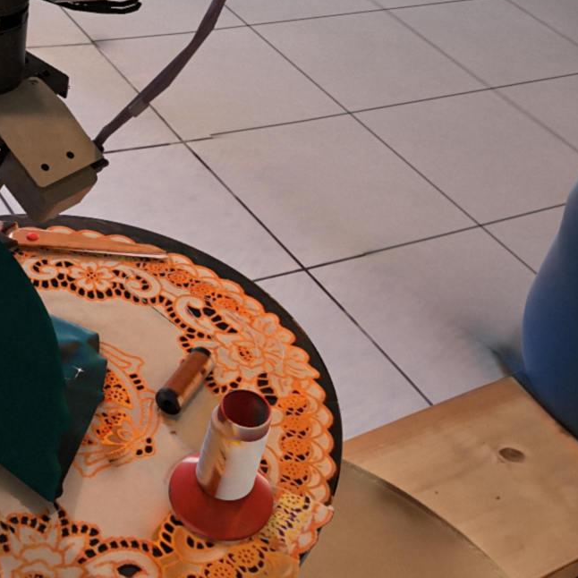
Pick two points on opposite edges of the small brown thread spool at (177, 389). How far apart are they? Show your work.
Real size ~ 6.2 cm
Endpoints: (161, 411), (209, 349)
Apparent size = sqrt((209 - 161)**2 + (411 - 349)**2) = 78 px
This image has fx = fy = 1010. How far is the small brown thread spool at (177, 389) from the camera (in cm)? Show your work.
Depth = focal length * real size / apparent size = 1010 * 6.2 / 78 = 80.3 cm
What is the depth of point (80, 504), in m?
0.681
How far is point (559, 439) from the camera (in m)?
1.639
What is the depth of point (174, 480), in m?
0.703
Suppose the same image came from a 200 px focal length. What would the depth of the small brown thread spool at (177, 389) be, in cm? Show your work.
Depth = focal length * real size / apparent size = 200 * 6.2 / 78 = 15.9 cm
